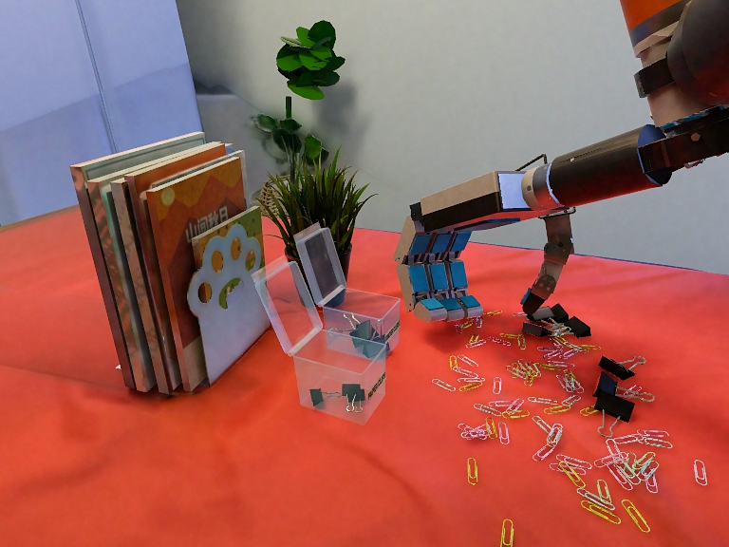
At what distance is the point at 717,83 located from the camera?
9.69 inches

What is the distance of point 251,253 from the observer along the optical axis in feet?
1.77

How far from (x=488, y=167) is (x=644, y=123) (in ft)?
2.16

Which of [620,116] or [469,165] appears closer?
[620,116]

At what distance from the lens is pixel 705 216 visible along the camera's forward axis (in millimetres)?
1965

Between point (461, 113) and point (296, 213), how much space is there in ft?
6.22

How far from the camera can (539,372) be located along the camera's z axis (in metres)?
0.50

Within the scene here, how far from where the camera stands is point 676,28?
0.919 feet

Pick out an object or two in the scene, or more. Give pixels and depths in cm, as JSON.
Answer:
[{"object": "paw shaped bookend", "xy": [239, 314], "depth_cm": 53.6}, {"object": "book", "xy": [93, 169], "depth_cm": 41.4}, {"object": "clear plastic box", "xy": [334, 365], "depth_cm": 49.8}, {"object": "green grass plant", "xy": [301, 208], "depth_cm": 60.8}]

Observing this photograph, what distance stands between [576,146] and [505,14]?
0.64 m

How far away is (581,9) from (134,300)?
2.10 metres

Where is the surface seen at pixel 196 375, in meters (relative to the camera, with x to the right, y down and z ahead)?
(-0.173, 0.105, 0.491)

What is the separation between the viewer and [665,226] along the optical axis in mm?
2046

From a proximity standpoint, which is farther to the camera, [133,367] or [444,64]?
[444,64]

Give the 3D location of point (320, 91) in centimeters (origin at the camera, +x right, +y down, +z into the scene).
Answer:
(-20.3, -83.7, 220.1)

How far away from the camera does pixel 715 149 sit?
0.969 feet

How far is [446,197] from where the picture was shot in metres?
0.48

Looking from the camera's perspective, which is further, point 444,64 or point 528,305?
point 444,64
